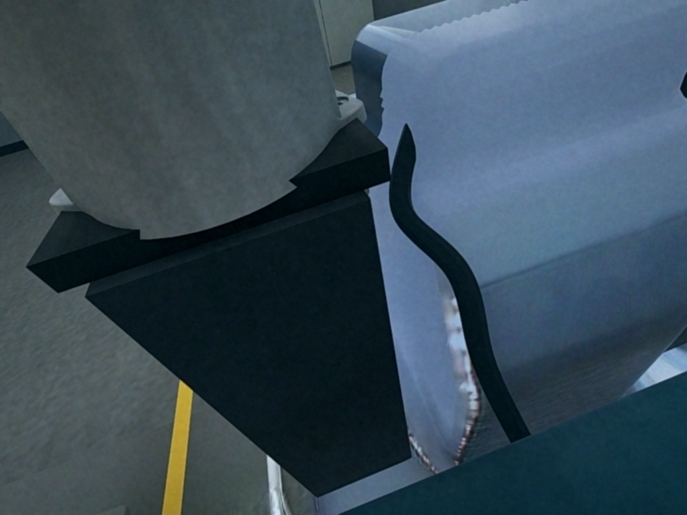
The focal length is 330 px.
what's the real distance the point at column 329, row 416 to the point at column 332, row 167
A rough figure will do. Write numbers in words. twenty-four centimetres
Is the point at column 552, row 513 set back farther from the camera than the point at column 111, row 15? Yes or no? no
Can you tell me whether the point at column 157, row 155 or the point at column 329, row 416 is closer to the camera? the point at column 157, row 155
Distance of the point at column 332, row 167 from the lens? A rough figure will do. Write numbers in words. sixteen centimetres
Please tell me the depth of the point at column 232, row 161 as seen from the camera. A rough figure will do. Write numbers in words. fourteen centimetres
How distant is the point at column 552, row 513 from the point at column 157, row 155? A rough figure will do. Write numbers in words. sixteen centimetres
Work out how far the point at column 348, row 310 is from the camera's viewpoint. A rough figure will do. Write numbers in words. twenty-one centimetres
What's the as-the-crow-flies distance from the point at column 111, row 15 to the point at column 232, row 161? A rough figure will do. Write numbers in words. six centimetres
